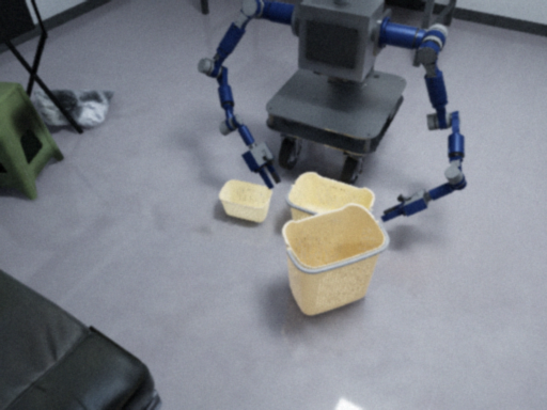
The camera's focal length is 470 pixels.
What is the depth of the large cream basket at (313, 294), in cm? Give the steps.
Actual span ~ 36.4 cm
Edge pixels: (288, 271), (388, 242)
Span in the image = sqrt((388 - 288)**2 + (271 - 242)**2) = 104 px
Depth = focal length * actual span / span in the image = 470 * 36.4 / 104 = 164.5 cm
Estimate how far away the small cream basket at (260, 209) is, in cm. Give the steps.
Actual span ~ 22.6 cm
Edge pixels: (219, 193), (269, 206)
Span in the image = sqrt((269 - 219)**2 + (206 - 193)**2) = 52 px
Depth = focal length * actual span / span in the image = 470 * 22.6 / 52 = 204.3 cm
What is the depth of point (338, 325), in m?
1.706
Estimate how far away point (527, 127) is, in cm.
255.4
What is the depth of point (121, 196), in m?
2.205
